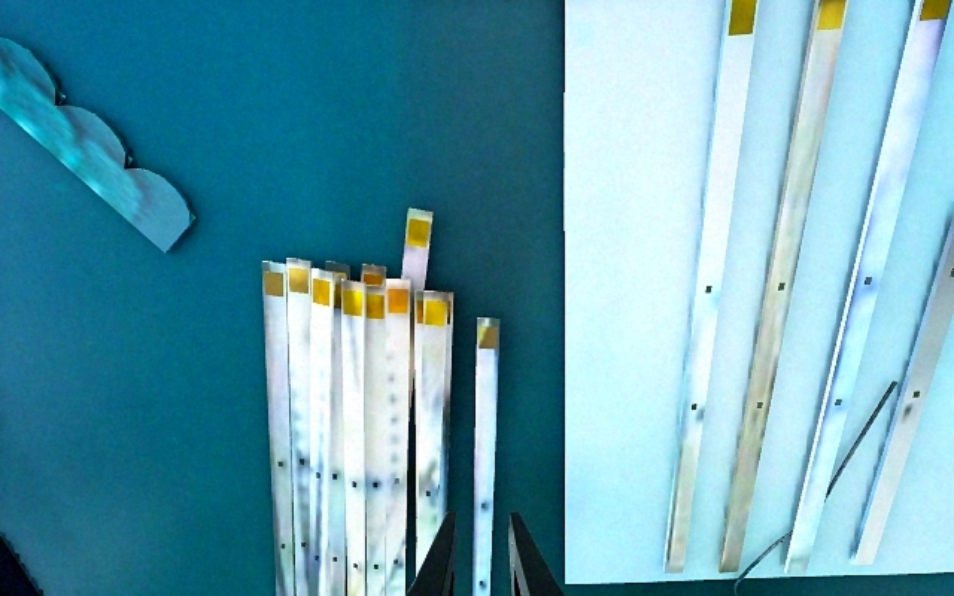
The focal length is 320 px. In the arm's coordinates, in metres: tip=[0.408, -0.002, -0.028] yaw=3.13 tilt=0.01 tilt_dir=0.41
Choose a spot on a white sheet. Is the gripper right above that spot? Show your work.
White sheet: pixel (658, 76)
Spot straight below the gripper: (482, 455)
Gap right in the image ≈ 0.056 m
Gap up in the image ≈ 0.148 m
Image right, in the arm's axes = (cos(yaw), sin(yaw)) = (cos(3.13), sin(3.13)) = (-1.000, 0.012)
Image up, in the arm's axes = (-sin(yaw), cos(yaw)) = (-0.012, -1.000)
Move = gap right * image right + gap up * image up = 0.056 * (-1.000, 0.012) + 0.148 * (-0.012, -1.000) = (-0.058, -0.147) m
New position = tip + move = (0.408, -0.002) + (-0.058, -0.147) = (0.350, -0.149) m
Distance to move = sqrt((-0.058)^2 + (-0.147)^2) = 0.158 m
Lined up (within 0.02 m)? 0.158 >= 0.02, so no
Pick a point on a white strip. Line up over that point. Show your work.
White strip: pixel (489, 352)
Spot straight below the gripper: (482, 455)
Gap right in the image ≈ 0.002 m
Gap up in the image ≈ 0.050 m
Image right, in the arm's axes = (cos(yaw), sin(yaw)) = (cos(3.13), sin(3.13)) = (-1.000, 0.012)
Image up, in the arm's axes = (-sin(yaw), cos(yaw)) = (-0.012, -1.000)
Move = gap right * image right + gap up * image up = 0.002 * (-1.000, 0.012) + 0.050 * (-0.012, -1.000) = (-0.003, -0.050) m
New position = tip + move = (0.408, -0.002) + (-0.003, -0.050) = (0.405, -0.052) m
Distance to move = sqrt((-0.003)^2 + (-0.050)^2) = 0.050 m
Lined up before the move (within 0.02 m)? 0.050 >= 0.02, so no
